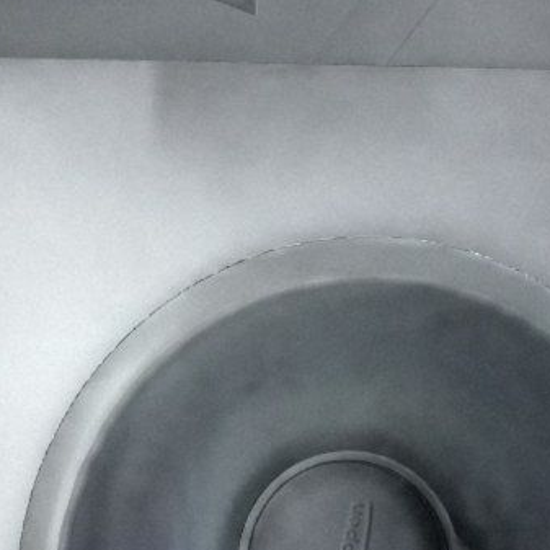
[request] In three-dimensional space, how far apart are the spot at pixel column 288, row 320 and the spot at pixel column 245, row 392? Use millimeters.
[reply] 30 millimetres
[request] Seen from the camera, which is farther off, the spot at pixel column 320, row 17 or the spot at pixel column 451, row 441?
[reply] The spot at pixel column 451, row 441
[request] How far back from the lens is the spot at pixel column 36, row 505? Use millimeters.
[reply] 199 millimetres
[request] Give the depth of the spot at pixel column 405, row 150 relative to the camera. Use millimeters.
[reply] 215 millimetres
